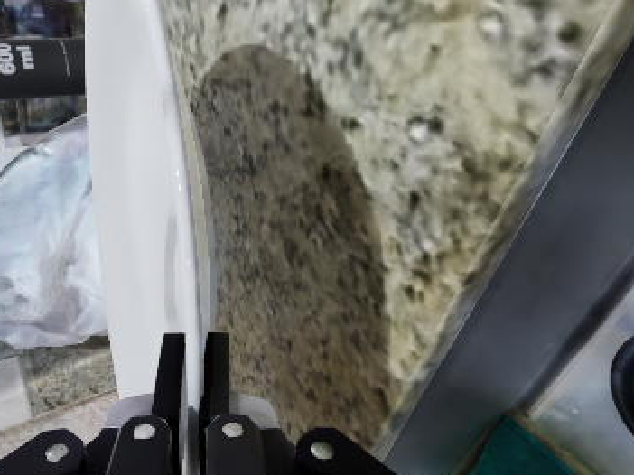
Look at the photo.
**Estimate the extra distance from the camera to pixel 517,367 compared with the dinner plate located at 170,280.**
about 12.5 centimeters

**Say how far the dinner plate located at 170,280 is from pixel 159,212.**
about 3.3 centimeters

**What's the z-distance of pixel 546,31 from the camera?**
about 17.1 centimeters

**For this image, determine the depth of pixel 394,139.**
about 22.5 centimeters

